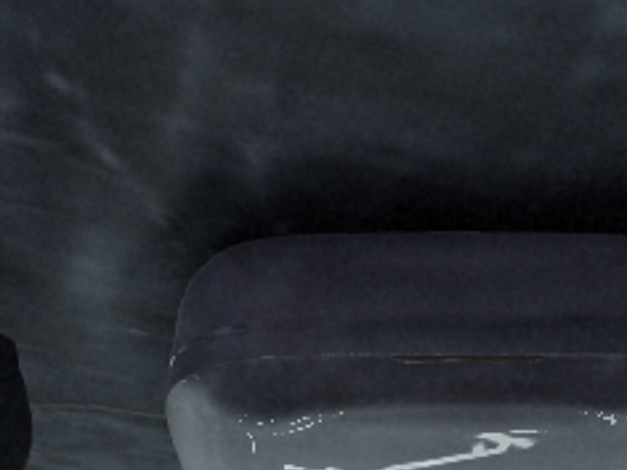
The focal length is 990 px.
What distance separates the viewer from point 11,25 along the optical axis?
2.68 inches

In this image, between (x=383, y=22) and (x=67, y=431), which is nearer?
(x=383, y=22)

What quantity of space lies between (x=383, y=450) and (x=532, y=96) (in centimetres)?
2.9

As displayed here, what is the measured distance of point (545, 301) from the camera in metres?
0.076

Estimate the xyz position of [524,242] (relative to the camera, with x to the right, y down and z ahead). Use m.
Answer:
(0.017, 0.001, 0.080)

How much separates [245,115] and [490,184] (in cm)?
2.0

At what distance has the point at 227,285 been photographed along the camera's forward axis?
0.080 meters

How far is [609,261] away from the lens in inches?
3.08

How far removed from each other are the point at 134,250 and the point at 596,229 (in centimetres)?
4.0

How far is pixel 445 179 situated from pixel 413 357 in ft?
0.048

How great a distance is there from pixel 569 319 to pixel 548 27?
0.023 metres

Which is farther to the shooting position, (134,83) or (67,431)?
(67,431)

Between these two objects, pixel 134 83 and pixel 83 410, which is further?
pixel 83 410

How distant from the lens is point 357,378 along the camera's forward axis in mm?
74

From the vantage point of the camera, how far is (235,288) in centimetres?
8.0

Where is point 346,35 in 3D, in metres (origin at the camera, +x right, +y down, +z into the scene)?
(0.002, -0.014, 0.067)

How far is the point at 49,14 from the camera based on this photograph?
6.7cm

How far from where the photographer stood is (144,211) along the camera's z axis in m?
0.083

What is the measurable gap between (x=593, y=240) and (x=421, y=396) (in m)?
0.020

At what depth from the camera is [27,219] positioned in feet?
0.277

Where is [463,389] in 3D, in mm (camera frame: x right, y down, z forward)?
(11, 11, 73)
